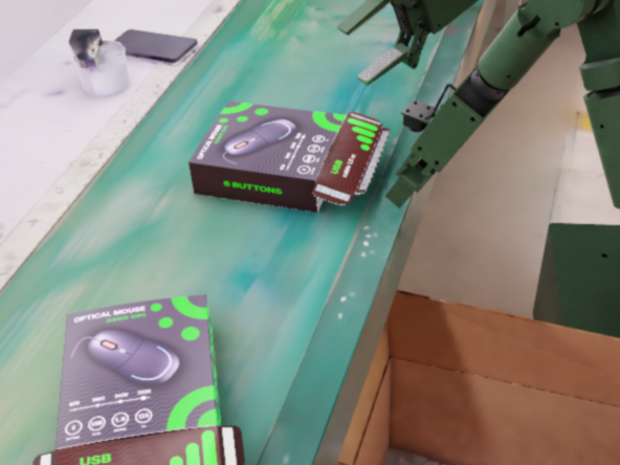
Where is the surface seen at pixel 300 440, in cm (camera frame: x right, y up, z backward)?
(-1.0, -21.2, -85.1)

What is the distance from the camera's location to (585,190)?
2348 millimetres

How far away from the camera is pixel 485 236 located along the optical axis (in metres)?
2.224

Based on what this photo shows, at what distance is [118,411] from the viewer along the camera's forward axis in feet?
2.685

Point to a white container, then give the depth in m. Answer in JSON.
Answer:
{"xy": [113, 80], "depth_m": 1.365}

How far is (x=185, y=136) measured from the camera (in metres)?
1.281

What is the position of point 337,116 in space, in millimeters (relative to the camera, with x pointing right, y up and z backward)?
(39, 165, -1199)

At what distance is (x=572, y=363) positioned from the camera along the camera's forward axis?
1.241 metres

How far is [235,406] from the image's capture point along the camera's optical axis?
2.919 feet

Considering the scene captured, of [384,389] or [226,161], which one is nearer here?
[226,161]

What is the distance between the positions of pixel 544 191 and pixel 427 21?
4.185 ft

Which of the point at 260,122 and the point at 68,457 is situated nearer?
the point at 68,457

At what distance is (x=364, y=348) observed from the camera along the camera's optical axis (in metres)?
0.994

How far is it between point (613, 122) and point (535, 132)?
1870 mm

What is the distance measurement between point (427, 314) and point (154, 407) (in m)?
0.556

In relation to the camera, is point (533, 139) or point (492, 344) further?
point (533, 139)

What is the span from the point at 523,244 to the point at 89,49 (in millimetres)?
1285

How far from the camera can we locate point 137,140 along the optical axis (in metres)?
1.279
